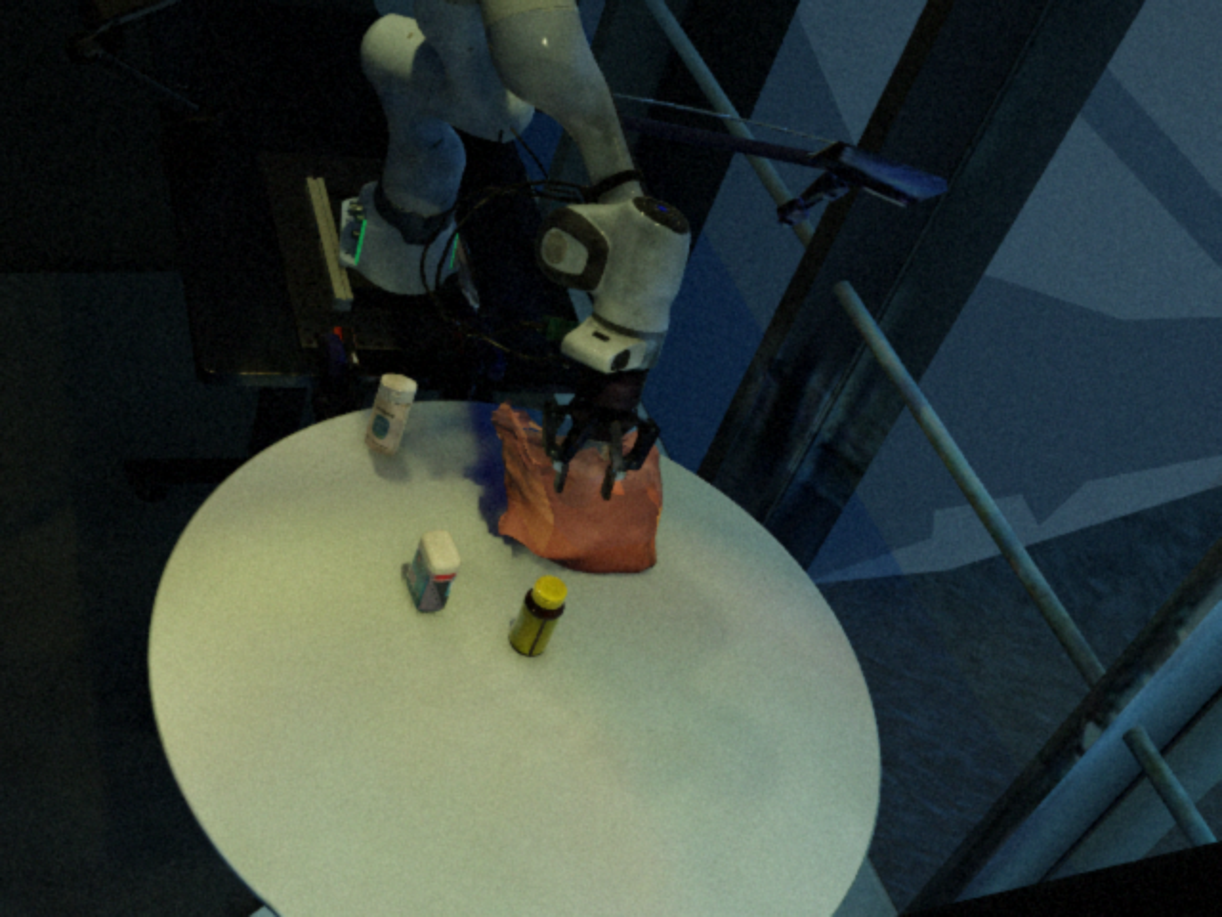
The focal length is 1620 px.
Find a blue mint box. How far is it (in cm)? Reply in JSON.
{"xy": [432, 549], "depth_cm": 191.2}
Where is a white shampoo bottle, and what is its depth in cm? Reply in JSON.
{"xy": [390, 434], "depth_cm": 209.8}
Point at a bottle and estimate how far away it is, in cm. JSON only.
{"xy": [533, 640], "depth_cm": 194.2}
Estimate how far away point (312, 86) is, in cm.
278.6
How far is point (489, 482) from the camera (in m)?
2.152
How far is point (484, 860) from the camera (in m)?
1.757
